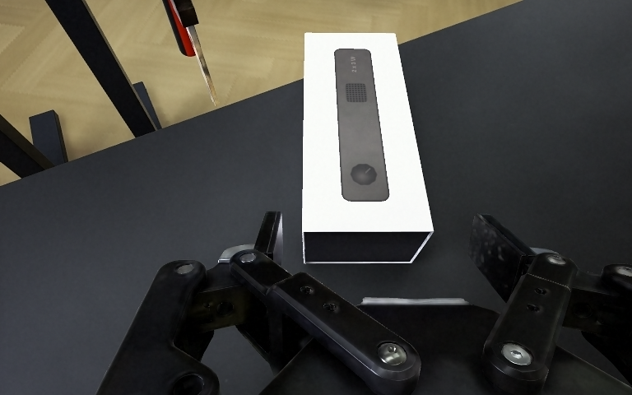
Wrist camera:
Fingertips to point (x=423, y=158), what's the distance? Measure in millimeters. 99 millimeters
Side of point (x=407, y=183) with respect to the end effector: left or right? right
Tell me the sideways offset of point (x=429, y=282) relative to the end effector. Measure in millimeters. 38 millimeters right
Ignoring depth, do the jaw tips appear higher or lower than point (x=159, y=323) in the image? higher
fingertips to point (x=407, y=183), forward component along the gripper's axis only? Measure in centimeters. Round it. 2 centimeters
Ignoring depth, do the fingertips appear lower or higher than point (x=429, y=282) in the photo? higher
